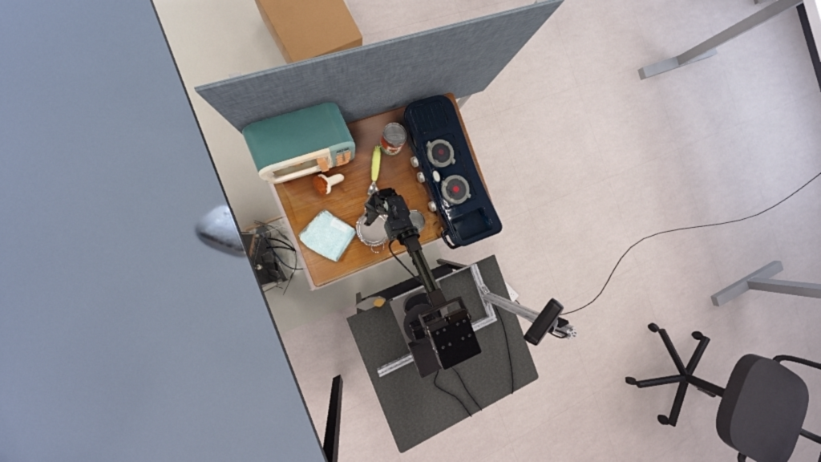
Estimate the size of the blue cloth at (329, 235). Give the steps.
True size ≈ 12.0 cm
Endpoints: (309, 223), (346, 247)
Size in the image = √((346 − 309)² + (247 − 223)²) = 44 px
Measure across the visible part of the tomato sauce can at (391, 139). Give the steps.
True size ≈ 9.4 cm
Endpoints: (385, 153), (399, 124)
Size in the image = √((399 − 385)² + (153 − 124)²) = 32 px
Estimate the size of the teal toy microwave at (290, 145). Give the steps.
True size ≈ 22.6 cm
Endpoints: (251, 157), (348, 130)
Size in the image = √((348 − 251)² + (157 − 130)²) = 101 px
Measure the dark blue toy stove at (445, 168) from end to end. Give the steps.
True size ≈ 44.4 cm
Endpoints: (418, 99), (476, 242)
Size in the image = √((476 − 418)² + (242 − 99)²) = 154 px
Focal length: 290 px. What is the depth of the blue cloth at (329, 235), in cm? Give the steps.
Depth = focal length × true size / size in the image = 290 × 12.0 / 44 = 79.1 cm
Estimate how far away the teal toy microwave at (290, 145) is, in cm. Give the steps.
Depth = focal length × true size / size in the image = 290 × 22.6 / 101 = 64.9 cm
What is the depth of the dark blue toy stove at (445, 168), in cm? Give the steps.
Depth = focal length × true size / size in the image = 290 × 44.4 / 154 = 83.6 cm
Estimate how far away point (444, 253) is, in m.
1.58
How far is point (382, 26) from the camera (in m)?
1.54
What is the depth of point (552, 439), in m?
1.69
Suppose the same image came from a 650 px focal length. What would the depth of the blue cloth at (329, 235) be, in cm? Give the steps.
Depth = focal length × true size / size in the image = 650 × 12.0 / 44 = 177.3 cm
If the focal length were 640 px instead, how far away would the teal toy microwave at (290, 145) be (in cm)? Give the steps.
Depth = focal length × true size / size in the image = 640 × 22.6 / 101 = 143.2 cm
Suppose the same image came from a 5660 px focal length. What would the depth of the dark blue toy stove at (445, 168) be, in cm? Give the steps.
Depth = focal length × true size / size in the image = 5660 × 44.4 / 154 = 1631.8 cm
